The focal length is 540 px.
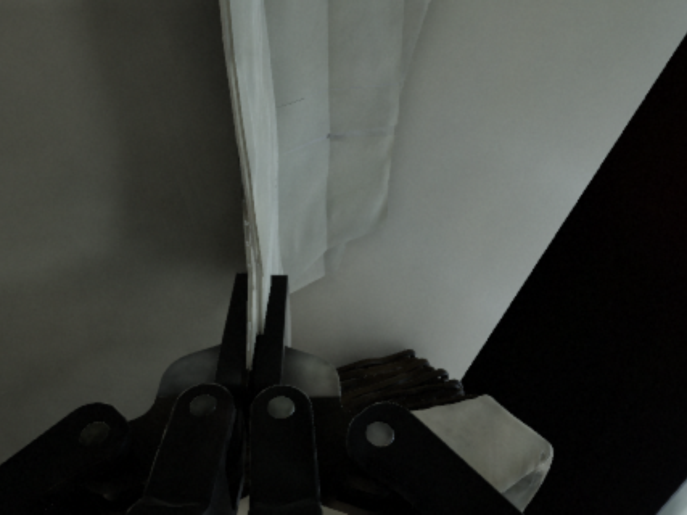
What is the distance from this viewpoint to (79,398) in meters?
0.183

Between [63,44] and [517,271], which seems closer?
[63,44]

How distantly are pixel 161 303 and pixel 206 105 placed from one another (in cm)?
7.0

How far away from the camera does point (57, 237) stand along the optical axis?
15.0 cm

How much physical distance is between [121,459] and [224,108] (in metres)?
0.104

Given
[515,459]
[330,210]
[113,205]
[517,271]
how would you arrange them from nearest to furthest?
1. [113,205]
2. [330,210]
3. [515,459]
4. [517,271]

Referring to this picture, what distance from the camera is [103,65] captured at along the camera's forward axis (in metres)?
0.135

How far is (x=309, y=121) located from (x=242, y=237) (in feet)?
0.159

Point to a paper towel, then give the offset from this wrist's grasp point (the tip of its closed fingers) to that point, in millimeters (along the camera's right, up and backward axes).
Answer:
[293, 102], offset (6, 58, -16)

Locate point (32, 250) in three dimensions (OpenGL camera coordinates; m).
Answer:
(-0.088, 0.002, -0.147)

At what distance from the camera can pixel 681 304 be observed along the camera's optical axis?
728 millimetres

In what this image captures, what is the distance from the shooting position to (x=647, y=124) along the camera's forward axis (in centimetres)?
77.7

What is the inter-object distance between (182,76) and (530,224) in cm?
22.4

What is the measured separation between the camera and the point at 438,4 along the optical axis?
189 millimetres

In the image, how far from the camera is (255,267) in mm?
109

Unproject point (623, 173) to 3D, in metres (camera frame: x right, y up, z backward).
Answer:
(0.401, 0.121, -0.788)

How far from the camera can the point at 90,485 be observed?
0.096 meters

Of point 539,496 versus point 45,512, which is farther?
point 539,496
